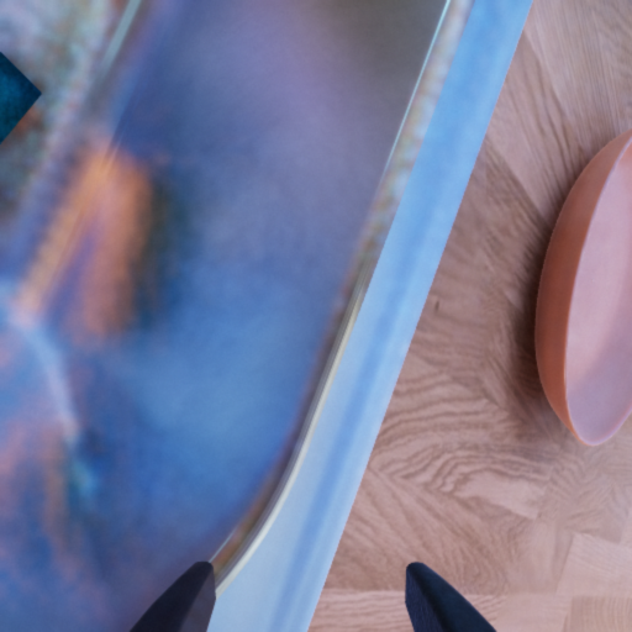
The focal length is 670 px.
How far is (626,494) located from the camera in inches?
23.80

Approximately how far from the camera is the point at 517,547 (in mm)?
423

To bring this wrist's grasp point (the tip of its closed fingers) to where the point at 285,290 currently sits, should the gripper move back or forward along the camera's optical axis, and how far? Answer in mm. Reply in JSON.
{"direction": "forward", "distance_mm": 70}

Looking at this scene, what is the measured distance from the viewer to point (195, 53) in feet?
1.019

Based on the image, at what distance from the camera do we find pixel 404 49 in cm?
24.6

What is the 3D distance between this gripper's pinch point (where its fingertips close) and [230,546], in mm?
46

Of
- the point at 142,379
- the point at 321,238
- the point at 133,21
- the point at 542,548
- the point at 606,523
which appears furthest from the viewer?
the point at 606,523

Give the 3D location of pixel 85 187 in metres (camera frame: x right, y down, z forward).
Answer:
(-0.110, -0.061, 0.317)

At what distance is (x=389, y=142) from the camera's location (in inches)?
9.30

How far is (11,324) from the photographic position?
1.014 ft

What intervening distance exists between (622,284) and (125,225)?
33.4 cm

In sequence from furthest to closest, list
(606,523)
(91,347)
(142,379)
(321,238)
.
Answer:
(606,523) → (91,347) → (142,379) → (321,238)

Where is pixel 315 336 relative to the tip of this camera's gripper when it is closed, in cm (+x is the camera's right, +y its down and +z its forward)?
(0.1, -6.1, 5.7)

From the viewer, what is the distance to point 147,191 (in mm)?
296

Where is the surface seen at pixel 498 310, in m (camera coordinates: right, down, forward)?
(0.091, -0.003, 0.331)

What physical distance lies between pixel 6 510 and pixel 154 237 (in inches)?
4.73

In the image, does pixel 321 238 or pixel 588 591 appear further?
pixel 588 591

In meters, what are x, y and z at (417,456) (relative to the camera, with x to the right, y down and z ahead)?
(0.046, 0.063, 0.302)

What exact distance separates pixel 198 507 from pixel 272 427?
0.036 metres

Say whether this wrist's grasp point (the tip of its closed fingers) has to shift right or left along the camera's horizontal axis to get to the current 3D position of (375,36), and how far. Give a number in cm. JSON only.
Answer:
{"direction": "right", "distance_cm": 2.4}

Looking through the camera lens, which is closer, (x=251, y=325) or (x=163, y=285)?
(x=251, y=325)

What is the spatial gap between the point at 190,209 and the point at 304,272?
7.0 centimetres

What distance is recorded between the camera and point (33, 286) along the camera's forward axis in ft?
1.021

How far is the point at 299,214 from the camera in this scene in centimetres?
24.7

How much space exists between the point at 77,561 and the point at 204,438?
0.055 m

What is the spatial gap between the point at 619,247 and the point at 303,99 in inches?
10.45

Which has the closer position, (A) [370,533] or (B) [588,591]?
(A) [370,533]
